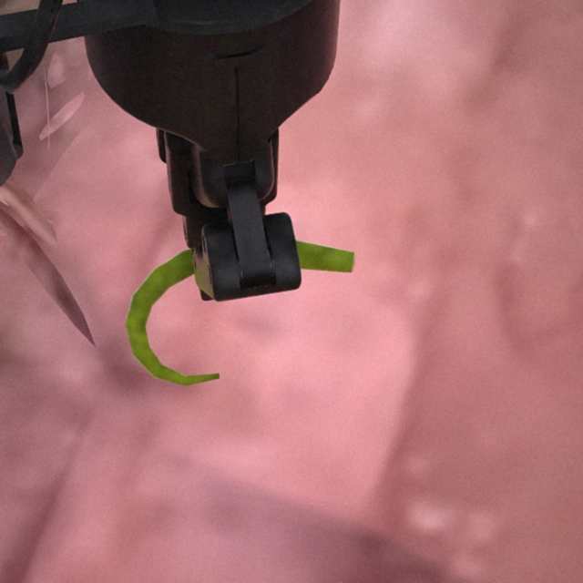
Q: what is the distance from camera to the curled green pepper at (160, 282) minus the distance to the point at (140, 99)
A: Roughly 123 mm.
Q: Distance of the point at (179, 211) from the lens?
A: It's 453 mm away.
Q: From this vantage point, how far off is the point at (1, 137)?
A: Around 347 mm.
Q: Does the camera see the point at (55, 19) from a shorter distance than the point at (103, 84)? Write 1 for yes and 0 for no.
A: 1
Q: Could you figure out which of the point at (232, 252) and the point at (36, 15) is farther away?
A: Probably the point at (232, 252).
